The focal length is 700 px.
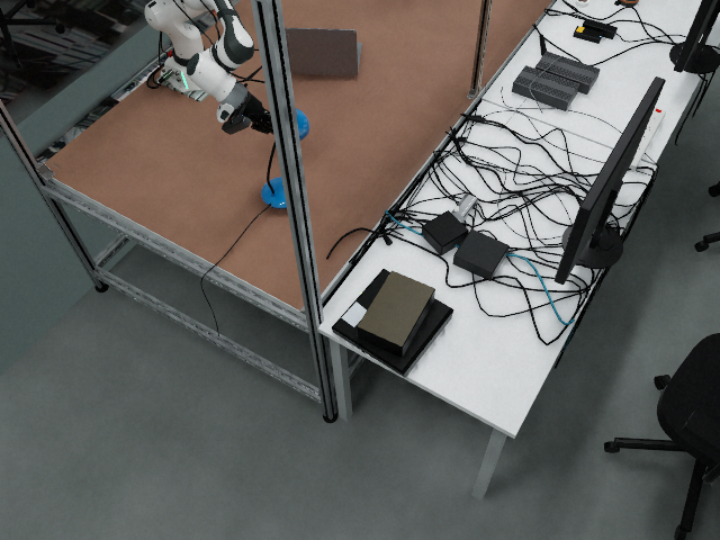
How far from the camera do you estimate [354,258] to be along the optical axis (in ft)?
7.64

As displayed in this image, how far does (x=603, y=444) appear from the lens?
2707mm

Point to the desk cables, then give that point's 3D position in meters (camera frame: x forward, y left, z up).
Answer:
(576, 196), at (2.454, -0.757, 0.258)

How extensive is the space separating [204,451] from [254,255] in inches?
34.93

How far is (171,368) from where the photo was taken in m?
2.95

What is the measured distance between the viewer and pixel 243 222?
2.43 meters

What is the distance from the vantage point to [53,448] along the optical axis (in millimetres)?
2762

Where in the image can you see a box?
(383, 320)

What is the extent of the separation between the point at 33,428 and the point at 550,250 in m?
2.12

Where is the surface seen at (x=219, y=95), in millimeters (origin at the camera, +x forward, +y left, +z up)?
(2084, 416, 519)

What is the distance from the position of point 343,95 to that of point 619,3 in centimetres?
132.9

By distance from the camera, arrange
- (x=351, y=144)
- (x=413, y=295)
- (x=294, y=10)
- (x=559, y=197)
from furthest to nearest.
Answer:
(x=294, y=10)
(x=351, y=144)
(x=559, y=197)
(x=413, y=295)

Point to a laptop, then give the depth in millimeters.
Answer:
(345, 51), 2756 millimeters

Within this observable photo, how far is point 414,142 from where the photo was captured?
8.635ft

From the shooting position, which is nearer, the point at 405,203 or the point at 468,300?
the point at 468,300

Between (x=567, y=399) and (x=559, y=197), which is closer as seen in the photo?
(x=559, y=197)

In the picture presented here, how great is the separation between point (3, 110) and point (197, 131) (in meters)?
0.67

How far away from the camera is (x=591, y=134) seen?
2.65 m

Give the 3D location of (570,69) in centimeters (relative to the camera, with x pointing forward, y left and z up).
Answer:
(277.8, -83.5, 79.5)

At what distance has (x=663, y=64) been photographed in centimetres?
286.3
